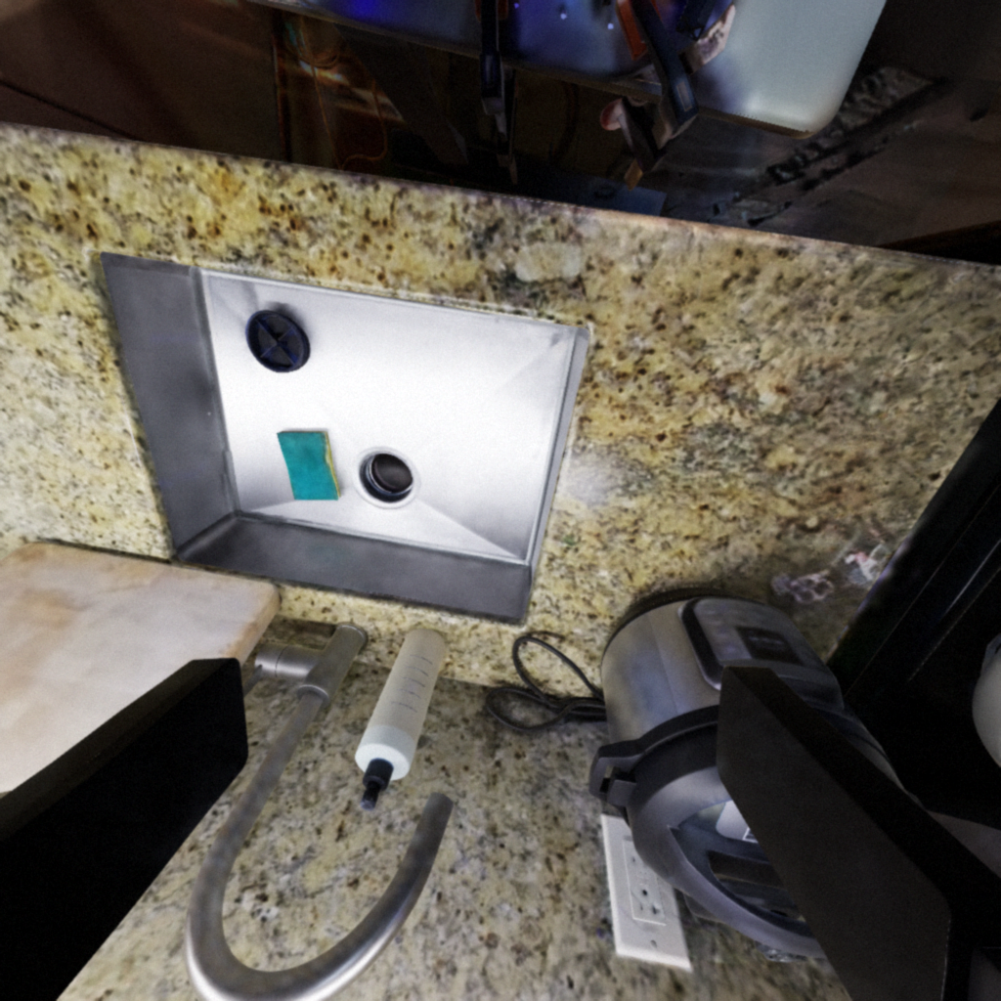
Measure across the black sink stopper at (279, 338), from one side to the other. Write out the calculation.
Physical size ≈ 7.9 cm
Edges: (258, 360), (296, 322)
Size in the image = √((296 - 258)² + (360 - 322)²) = 54 px
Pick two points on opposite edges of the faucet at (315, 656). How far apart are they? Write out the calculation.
Physical size ≈ 7.8 cm
Edges: (297, 646), (345, 673)
Size in the image = √((345 - 297)² + (673 - 646)²) = 55 px
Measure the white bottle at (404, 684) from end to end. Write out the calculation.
Physical size ≈ 17.3 cm
Edges: (383, 758), (422, 627)
Size in the image = √((422 - 383)² + (758 - 627)²) = 137 px
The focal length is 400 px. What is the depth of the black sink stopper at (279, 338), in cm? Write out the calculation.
Distance = focal length · physical size / size in the image = 400 · 7.9 / 54 = 58.5 cm
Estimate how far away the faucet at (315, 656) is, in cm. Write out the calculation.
Distance = focal length · physical size / size in the image = 400 · 7.8 / 55 = 56.7 cm
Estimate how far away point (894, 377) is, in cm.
38.3
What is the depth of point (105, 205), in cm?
38.9
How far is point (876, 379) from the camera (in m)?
0.385
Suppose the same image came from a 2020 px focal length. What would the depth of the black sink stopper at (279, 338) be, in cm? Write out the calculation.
Distance = focal length · physical size / size in the image = 2020 · 7.9 / 54 = 295.5 cm
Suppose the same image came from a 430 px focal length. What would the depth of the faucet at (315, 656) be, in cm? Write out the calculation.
Distance = focal length · physical size / size in the image = 430 · 7.8 / 55 = 61.0 cm
